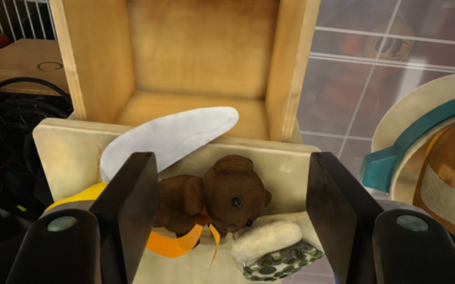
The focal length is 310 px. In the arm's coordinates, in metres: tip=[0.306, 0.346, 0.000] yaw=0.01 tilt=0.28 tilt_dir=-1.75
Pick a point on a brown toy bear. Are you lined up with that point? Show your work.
Brown toy bear: at (237, 192)
Spot straight below the gripper: (236, 112)
Error right in the image ≈ 0.002 m
Error up in the image ≈ -0.027 m
Image right, in the arm's axes = (cos(yaw), sin(yaw)) = (cos(0.01), sin(0.01)) = (1.000, 0.010)
Image up, in the arm's axes = (-sin(yaw), cos(yaw)) = (-0.010, 1.000)
Move = error right × image right + error up × image up = 0.002 × (1.000, 0.010) + (-0.027) × (-0.010, 1.000) = (0.002, -0.027) m
New position = tip + move = (0.306, 0.346) + (0.002, -0.027) = (0.308, 0.319) m
Distance to move = √(0.002² + (-0.027)²) = 0.027 m
Lined up (within 0.02 m)? 0.027 ≥ 0.02, so no
